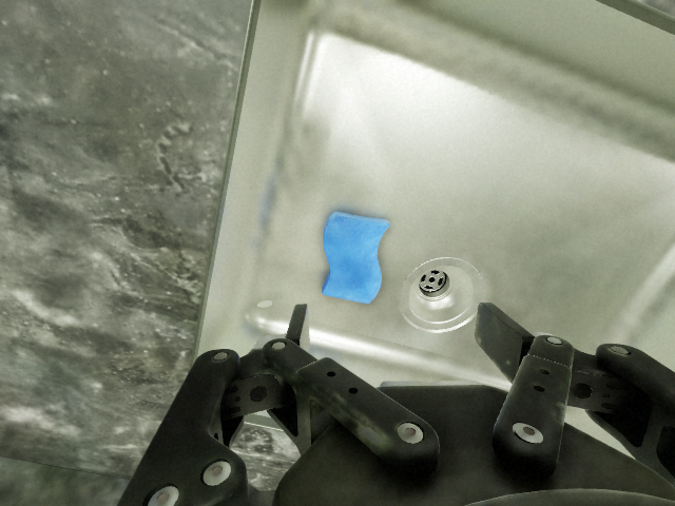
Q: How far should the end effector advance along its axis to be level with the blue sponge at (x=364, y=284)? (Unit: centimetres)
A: 20.8 centimetres
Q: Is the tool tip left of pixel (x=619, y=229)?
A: yes
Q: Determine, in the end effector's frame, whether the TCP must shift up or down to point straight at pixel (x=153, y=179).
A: up
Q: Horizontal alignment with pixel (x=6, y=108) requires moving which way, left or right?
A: left
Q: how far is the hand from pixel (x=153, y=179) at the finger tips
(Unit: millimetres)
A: 178 millimetres
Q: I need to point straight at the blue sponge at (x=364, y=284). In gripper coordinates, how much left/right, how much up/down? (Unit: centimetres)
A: 0.7 centimetres to the right / 6.1 centimetres down
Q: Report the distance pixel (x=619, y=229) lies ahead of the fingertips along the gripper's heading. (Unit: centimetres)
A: 21.6 centimetres
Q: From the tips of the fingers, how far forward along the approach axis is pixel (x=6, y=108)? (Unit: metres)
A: 0.054 metres
